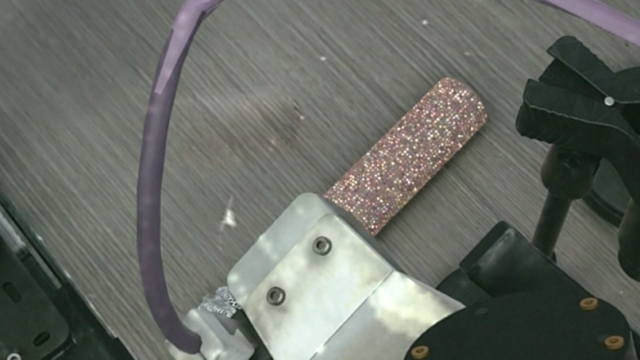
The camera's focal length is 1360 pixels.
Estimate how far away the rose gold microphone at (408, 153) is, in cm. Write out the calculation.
True span ≈ 3.9 cm
Edges: (387, 132), (432, 177)
Apparent span = √((432 - 387)² + (177 - 132)²) = 64 px
Depth = focal length × true span / apparent span = 1360 × 3.9 / 64 = 82.9 cm
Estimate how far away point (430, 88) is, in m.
0.89
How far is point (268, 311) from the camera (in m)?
0.41
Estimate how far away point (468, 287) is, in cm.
80.1
